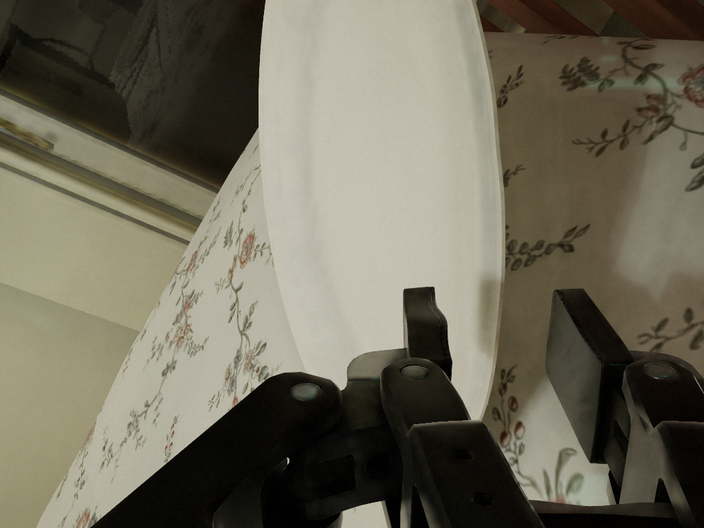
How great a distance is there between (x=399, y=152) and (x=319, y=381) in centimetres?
17.1

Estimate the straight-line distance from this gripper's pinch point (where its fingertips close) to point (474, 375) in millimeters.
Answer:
38

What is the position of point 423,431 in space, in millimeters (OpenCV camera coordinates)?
(10, 23, 101)

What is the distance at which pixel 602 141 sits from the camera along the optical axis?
0.280 metres

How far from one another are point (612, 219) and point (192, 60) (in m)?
0.650

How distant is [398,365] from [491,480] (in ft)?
0.127

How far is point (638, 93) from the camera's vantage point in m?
0.275

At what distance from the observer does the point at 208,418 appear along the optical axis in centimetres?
47.3

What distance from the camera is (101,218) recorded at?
77.6 cm

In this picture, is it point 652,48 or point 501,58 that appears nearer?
point 652,48

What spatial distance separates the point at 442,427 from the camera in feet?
0.336

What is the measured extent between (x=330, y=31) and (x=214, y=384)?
0.807 feet

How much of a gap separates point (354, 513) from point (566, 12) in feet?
0.947

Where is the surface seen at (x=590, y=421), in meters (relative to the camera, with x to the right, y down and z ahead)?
(0.045, 0.030, 0.140)

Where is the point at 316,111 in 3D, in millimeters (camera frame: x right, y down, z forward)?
(-18, -76, 372)

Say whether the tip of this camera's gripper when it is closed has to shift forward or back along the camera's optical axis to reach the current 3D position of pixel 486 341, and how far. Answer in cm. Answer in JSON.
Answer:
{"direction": "forward", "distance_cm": 2.8}

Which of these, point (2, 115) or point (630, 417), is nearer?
point (630, 417)

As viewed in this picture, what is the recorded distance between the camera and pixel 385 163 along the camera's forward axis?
0.970 feet

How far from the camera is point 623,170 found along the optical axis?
0.265m

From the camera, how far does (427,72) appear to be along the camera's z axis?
9.86 inches

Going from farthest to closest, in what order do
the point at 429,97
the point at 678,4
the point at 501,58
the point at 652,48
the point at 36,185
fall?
the point at 36,185 > the point at 501,58 > the point at 678,4 > the point at 652,48 > the point at 429,97

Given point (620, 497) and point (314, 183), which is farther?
point (314, 183)

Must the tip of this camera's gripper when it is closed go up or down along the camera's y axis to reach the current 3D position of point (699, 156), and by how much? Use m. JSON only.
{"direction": "up", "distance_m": 0.050}

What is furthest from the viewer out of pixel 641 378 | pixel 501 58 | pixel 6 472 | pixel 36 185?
pixel 6 472

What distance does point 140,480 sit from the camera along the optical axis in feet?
1.741

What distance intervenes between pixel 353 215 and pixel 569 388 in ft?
0.642

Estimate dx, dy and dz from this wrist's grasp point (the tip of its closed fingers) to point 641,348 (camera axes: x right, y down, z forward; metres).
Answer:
(0.053, 0.010, 0.046)
